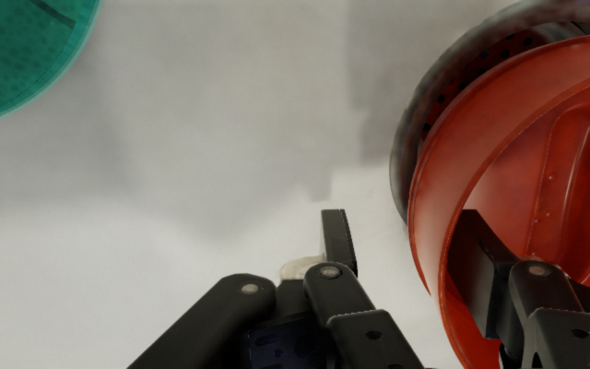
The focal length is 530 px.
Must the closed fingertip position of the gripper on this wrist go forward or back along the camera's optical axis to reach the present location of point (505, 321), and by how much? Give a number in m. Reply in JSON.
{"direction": "back", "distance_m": 0.041}

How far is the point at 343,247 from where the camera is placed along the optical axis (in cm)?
13.9

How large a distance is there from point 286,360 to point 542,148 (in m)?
0.130

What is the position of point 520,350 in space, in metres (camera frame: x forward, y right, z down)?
(0.123, 0.052, 0.038)

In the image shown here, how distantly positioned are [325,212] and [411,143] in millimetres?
53

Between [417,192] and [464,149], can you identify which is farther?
[417,192]

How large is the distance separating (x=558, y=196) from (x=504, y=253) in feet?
0.326

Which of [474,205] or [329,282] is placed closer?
[329,282]

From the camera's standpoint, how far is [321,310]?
0.351 feet

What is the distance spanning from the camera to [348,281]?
117 mm

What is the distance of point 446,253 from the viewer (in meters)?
0.150

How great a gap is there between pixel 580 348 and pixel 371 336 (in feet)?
0.113

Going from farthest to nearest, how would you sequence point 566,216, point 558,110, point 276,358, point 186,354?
1. point 566,216
2. point 558,110
3. point 276,358
4. point 186,354

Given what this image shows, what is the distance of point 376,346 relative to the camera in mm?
89

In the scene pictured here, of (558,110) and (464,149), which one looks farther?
(558,110)

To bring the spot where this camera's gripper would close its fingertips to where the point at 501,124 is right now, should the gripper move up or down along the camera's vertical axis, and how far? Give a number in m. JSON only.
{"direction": "up", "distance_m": 0.033}

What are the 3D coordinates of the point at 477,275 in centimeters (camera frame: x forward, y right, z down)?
(14.0, 4.8, 2.4)

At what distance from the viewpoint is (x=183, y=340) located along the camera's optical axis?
0.325 feet

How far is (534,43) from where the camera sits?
0.226 metres

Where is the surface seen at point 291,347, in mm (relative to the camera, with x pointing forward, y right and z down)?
(117, -1, 36)

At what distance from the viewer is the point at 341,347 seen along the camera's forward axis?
0.091 m

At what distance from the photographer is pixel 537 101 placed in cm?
14.0

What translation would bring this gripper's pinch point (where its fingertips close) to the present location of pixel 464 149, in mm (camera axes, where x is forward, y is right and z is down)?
(-11, 18, -27)

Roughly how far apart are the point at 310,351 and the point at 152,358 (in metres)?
0.039

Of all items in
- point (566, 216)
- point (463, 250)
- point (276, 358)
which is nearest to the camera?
point (276, 358)

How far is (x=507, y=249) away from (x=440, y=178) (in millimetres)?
36

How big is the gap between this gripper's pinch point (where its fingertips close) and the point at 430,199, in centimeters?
1.6
